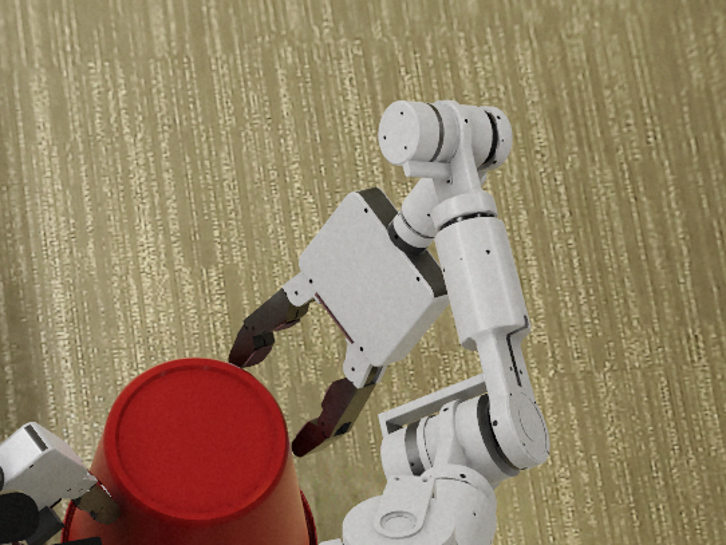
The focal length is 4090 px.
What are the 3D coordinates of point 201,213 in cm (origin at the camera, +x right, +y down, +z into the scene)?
(-20.1, -7.3, 509.0)

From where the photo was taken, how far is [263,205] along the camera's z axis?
5101mm

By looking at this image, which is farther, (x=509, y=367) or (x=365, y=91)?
(x=365, y=91)

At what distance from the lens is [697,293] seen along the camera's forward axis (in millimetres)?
5083

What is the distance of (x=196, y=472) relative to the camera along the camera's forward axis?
4414 millimetres

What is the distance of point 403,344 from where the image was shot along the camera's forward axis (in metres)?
4.338

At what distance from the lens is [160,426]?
4436mm

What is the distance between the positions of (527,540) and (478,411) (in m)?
0.865

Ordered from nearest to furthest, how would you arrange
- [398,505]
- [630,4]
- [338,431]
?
[398,505]
[338,431]
[630,4]

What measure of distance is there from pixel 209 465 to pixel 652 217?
0.928 meters

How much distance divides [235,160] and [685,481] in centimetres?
69.7

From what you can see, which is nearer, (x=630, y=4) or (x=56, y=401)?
(x=56, y=401)

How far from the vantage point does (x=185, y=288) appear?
503.9 cm

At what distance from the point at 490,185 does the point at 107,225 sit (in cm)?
48.4

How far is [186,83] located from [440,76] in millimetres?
322

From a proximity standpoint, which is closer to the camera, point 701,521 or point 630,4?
point 701,521

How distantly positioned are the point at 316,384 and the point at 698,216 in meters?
0.540

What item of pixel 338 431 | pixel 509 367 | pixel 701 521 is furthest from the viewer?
pixel 701 521

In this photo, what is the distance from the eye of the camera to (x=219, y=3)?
17.172 feet

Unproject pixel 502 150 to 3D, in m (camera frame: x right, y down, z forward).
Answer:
(0.143, -0.125, 4.196)

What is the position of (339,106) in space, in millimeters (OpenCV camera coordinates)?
(-30, -210, 5175)

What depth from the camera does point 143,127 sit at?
514.2cm

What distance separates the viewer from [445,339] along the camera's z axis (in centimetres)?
503.1
